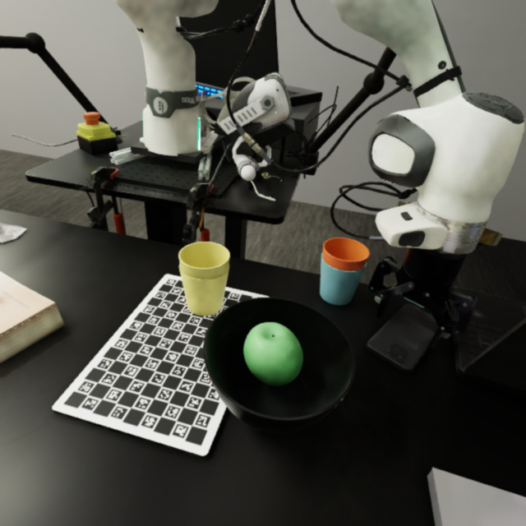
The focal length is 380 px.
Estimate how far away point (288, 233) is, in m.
2.420
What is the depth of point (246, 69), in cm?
113.7
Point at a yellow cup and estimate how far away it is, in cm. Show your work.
Location: (205, 260)
Edge pixels: (179, 260), (229, 260)
Apparent size = 229 - 179 = 50 px
Real size ≈ 7.4 cm
Depth = focal length * real size / apparent size = 380 * 7.4 / 50 = 56.2 cm
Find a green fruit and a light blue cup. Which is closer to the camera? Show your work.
Green fruit: pixel (273, 340), depth ≈ 45.5 cm
Light blue cup: pixel (333, 288), depth ≈ 64.4 cm
Compare the depths: 45.5 < 64.4
Answer: green fruit
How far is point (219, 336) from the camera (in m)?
0.490
